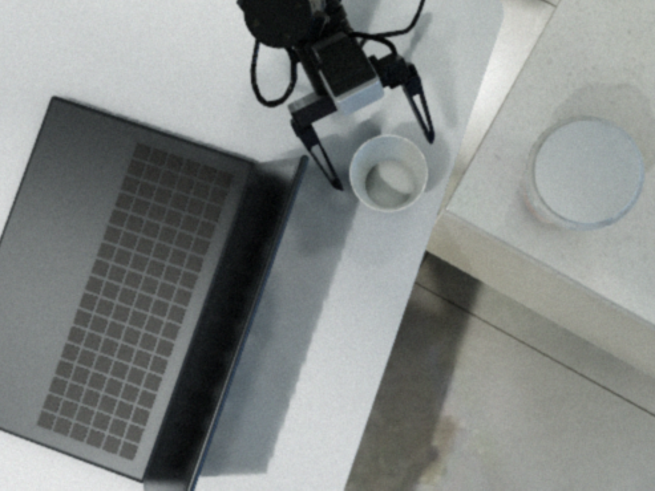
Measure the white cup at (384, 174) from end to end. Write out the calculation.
Real span ≈ 7.6 cm
Edges: (353, 190), (423, 155)
Apparent span = √((423 − 353)² + (190 − 155)²) = 78 px
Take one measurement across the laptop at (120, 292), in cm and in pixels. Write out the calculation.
Real span ≈ 35.8 cm
Edges: (64, 454), (175, 136)
Apparent span = √((175 − 64)² + (454 − 136)²) = 337 px
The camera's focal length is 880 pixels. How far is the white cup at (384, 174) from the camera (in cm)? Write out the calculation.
Depth = focal length × real span ÷ apparent span = 880 × 7.6 ÷ 78 = 85.7 cm
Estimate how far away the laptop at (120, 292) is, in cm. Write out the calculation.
Depth = focal length × real span ÷ apparent span = 880 × 35.8 ÷ 337 = 93.5 cm
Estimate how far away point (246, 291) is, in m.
0.739
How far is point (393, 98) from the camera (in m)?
0.952
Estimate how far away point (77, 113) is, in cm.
95.6
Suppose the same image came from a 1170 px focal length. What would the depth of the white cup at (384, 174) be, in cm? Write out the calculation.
Depth = focal length × real span ÷ apparent span = 1170 × 7.6 ÷ 78 = 114.0 cm
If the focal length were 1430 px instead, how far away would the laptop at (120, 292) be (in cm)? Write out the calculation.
Depth = focal length × real span ÷ apparent span = 1430 × 35.8 ÷ 337 = 151.9 cm
